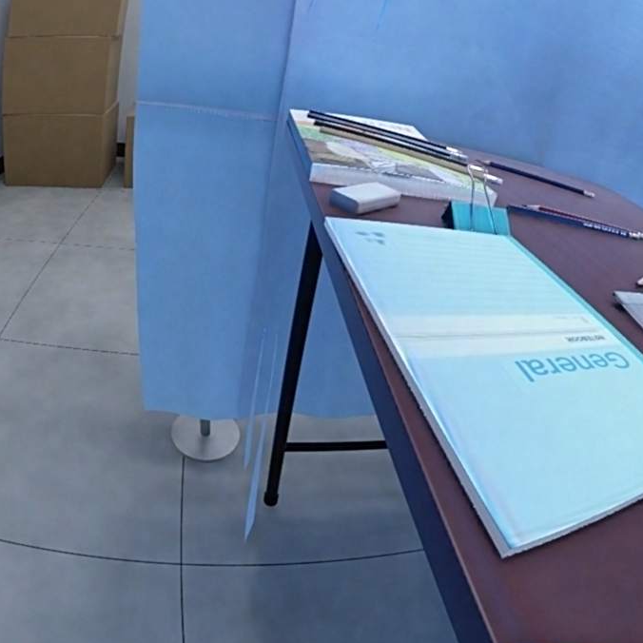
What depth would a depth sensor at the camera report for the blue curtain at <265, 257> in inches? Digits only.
25.7
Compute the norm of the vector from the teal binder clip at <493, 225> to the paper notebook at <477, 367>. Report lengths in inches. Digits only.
6.9
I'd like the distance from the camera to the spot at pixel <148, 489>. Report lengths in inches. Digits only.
34.2
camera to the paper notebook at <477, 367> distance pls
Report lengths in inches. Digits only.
6.6
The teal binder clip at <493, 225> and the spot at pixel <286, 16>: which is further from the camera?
spot at pixel <286, 16>
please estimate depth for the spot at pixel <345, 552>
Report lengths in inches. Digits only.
32.9
